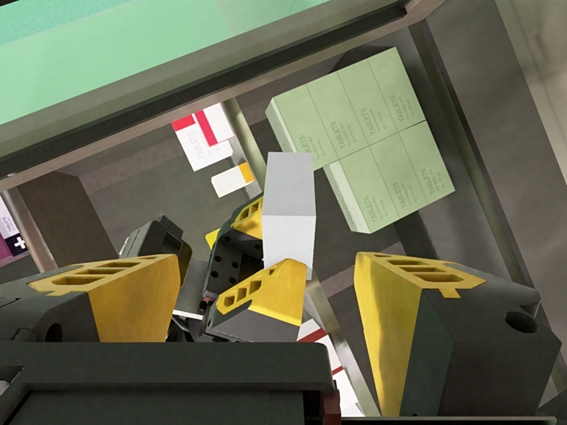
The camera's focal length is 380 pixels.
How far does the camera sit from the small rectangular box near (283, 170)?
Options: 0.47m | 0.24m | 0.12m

0.24m

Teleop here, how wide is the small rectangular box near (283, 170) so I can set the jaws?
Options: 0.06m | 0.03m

0.03m

